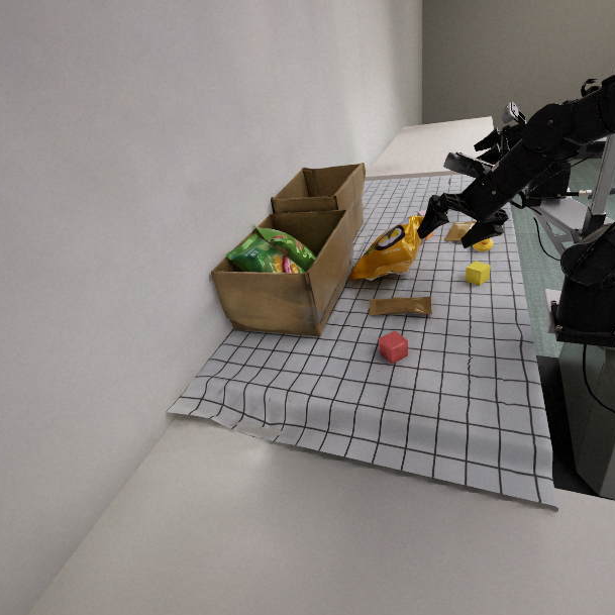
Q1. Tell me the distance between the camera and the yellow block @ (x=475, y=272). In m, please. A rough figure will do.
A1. 0.75 m.

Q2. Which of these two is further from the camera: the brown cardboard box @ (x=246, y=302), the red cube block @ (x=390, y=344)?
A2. The brown cardboard box.

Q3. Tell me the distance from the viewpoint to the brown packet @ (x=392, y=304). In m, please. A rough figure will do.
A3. 0.73 m.

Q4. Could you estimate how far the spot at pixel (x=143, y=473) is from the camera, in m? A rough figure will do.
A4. 0.55 m.

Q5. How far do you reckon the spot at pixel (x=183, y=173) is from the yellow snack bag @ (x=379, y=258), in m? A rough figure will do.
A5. 0.43 m.

